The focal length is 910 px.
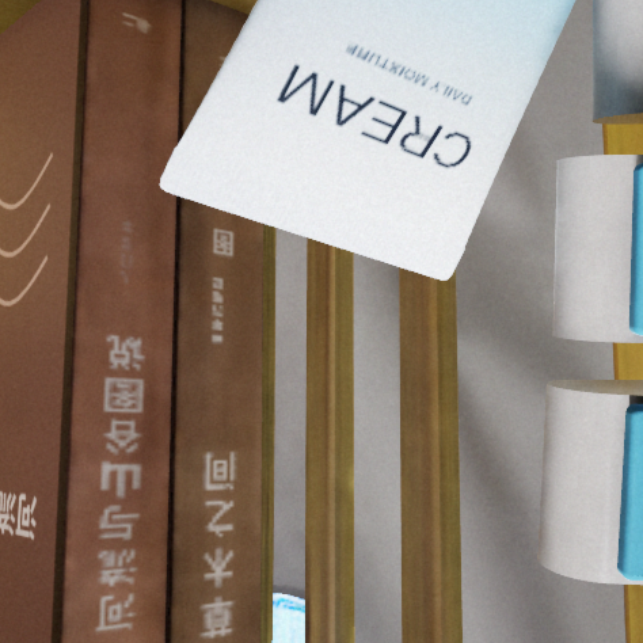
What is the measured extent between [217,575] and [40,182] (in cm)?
16.4

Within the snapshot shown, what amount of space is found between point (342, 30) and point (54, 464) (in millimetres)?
232

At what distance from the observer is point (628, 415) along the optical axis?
4.57 inches

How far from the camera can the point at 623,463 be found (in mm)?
117

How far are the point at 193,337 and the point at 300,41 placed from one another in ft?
0.755

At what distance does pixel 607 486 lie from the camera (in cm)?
11.8

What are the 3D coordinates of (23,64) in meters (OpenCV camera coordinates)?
(-0.124, -0.107, 0.370)

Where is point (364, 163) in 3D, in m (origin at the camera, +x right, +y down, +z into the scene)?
(0.006, -0.024, 0.135)

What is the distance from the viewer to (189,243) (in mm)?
345

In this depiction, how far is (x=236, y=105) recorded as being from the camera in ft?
0.408

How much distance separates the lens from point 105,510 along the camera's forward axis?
1.026 feet

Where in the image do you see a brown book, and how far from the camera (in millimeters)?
(220,376), 349 millimeters

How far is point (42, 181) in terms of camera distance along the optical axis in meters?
0.344

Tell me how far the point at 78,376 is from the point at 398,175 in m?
0.201

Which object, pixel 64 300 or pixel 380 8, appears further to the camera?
pixel 64 300

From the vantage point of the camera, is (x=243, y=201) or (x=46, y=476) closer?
(x=243, y=201)

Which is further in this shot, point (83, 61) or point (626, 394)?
point (83, 61)

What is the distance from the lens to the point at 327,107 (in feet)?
0.418
